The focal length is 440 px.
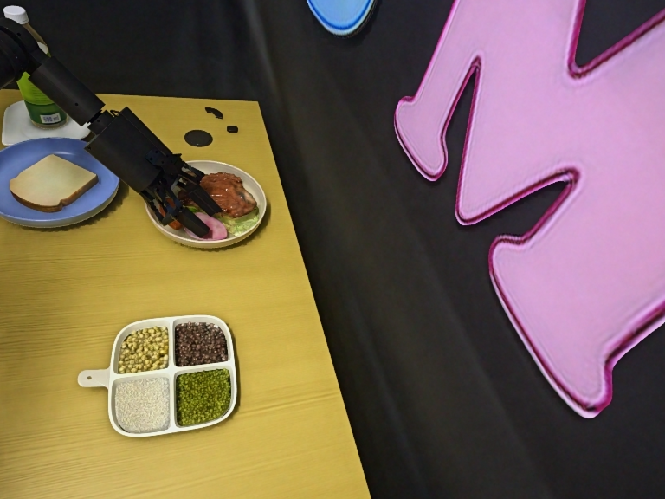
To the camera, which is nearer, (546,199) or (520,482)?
(546,199)

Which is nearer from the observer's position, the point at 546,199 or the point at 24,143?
the point at 546,199

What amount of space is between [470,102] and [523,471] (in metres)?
0.339

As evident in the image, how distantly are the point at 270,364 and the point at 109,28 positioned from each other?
111.2 centimetres

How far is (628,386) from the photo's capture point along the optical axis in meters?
0.286

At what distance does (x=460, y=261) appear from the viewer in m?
0.443

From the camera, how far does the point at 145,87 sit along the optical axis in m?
1.370

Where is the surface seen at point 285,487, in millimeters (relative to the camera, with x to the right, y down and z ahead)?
(-58, 295, 543)

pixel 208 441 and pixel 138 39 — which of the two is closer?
pixel 208 441

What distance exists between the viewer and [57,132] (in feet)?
2.770

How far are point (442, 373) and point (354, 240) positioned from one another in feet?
0.950

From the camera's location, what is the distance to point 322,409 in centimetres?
61.6

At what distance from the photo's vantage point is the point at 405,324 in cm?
59.4

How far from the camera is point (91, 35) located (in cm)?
123.6

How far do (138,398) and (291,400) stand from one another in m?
0.199

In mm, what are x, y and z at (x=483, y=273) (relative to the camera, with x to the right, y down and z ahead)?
(141, 22, 410)

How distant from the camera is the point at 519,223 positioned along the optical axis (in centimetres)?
35.9

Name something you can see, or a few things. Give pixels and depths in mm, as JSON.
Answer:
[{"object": "bread slice", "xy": [39, 184], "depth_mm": 733}, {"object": "white divided tray", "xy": [107, 379], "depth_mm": 559}]
